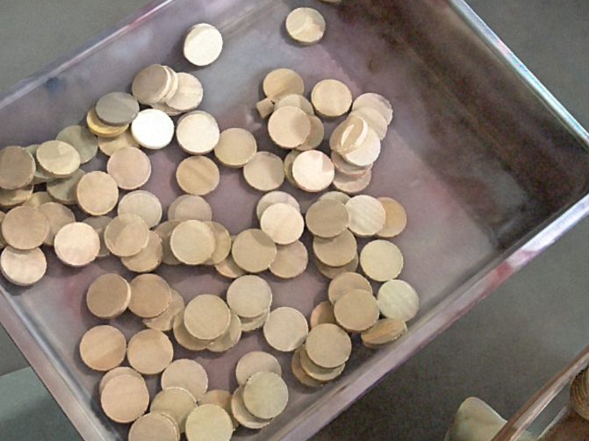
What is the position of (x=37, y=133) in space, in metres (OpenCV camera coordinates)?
(-0.205, -0.069, 0.747)

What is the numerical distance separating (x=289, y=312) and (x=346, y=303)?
1.75 inches

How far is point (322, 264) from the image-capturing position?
74.2 centimetres

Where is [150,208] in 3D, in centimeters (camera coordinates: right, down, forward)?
(-11.4, -1.0, 74.4)

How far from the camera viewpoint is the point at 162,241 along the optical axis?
0.732 m

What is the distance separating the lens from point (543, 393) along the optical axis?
61.8 cm

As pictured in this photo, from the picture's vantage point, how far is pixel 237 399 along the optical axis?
2.270ft

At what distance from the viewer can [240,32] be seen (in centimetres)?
81.5

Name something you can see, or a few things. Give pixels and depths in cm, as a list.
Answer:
- wooden disc (105,289): 71.1 cm

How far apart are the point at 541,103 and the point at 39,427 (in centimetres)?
81.3

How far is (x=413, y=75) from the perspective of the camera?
81.8 cm

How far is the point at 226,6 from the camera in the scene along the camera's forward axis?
2.605 ft

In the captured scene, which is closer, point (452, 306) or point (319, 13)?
point (452, 306)

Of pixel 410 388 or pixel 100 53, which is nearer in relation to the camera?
pixel 100 53

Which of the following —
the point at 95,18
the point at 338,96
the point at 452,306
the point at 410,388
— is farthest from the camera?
the point at 95,18

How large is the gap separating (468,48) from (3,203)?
1.286ft

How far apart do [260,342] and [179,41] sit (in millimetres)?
260

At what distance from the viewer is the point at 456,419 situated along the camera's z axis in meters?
1.027
